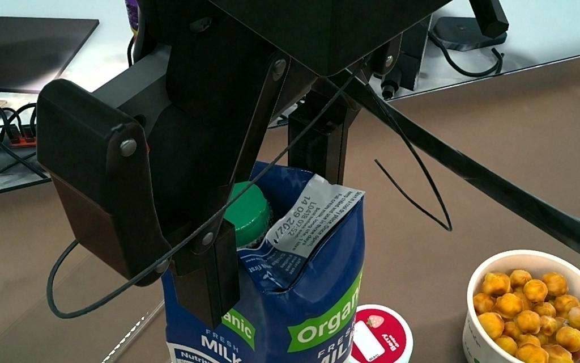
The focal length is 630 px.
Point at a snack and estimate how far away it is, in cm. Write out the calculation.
Position in the image: (498, 283)
Endpoints: (482, 285), (510, 285)
Apparent span = 510 - 482 = 28 px
Real span ~ 2.3 cm
Depth = focal length * real span / apparent span = 630 * 2.3 / 28 = 51.8 cm
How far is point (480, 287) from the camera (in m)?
0.560
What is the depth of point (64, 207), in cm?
17.2
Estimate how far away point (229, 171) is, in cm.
17.8
